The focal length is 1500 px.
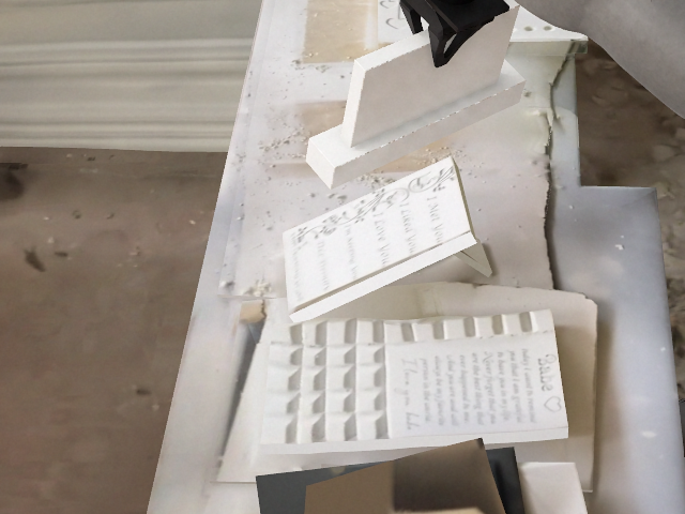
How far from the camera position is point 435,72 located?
5.052ft

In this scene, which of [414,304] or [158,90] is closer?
[414,304]

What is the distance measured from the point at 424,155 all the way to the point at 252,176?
19.1 centimetres

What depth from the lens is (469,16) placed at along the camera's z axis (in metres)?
1.43

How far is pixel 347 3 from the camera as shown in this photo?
1892 millimetres

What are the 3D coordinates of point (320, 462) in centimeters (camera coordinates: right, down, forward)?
(-2.0, 18.3, 134.7)

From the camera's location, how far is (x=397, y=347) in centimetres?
141.9

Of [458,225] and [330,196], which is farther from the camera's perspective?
[330,196]

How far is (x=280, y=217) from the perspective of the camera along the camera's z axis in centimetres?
159.4

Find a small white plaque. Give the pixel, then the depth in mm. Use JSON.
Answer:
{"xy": [314, 250], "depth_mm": 1504}

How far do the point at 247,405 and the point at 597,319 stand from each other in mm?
348

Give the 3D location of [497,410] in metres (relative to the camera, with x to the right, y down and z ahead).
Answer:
(0.139, 0.138, 1.351)

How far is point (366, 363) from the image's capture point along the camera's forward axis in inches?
55.37

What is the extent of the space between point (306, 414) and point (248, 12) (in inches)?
65.78

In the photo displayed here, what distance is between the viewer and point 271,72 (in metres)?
1.79

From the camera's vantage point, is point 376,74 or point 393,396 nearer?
point 393,396

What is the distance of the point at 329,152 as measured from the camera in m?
1.54

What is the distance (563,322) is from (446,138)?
316 mm
